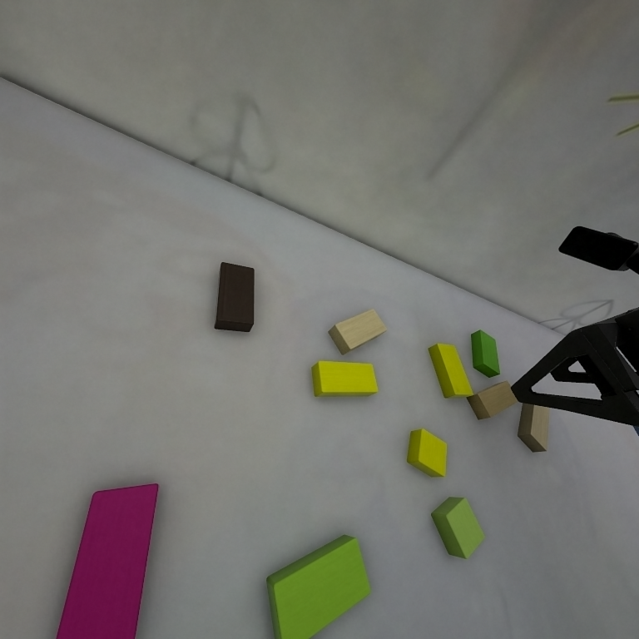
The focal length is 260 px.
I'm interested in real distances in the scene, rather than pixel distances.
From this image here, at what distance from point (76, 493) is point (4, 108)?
0.311 m

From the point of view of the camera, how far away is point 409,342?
0.968ft

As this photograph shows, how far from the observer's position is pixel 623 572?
10.48 inches

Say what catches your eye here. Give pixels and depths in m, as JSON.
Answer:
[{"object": "plain wooden block", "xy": [364, 330], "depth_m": 0.250}, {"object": "dark brown block", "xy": [239, 292], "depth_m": 0.211}, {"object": "small yellow block", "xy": [421, 443], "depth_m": 0.216}, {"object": "long yellow block", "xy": [327, 380], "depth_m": 0.206}, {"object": "magenta block", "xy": [112, 595], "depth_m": 0.110}, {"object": "long light green block", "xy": [333, 567], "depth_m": 0.149}]

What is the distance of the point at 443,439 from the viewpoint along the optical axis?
24.8cm

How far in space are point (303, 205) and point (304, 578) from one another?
12.94 inches

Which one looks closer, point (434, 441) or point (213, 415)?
point (213, 415)

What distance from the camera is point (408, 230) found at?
1.108 feet

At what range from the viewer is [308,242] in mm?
303

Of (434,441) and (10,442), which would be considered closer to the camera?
(10,442)

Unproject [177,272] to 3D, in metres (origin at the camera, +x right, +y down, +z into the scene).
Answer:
(-0.116, -0.038, 0.212)

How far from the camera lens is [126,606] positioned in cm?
11.0

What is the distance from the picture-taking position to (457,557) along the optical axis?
19.8 cm

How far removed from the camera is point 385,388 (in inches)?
9.76

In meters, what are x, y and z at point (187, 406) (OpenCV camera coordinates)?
(-0.086, 0.057, 0.169)

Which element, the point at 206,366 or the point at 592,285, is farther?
the point at 592,285

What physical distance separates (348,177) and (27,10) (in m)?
0.286

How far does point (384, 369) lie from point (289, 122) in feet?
0.841
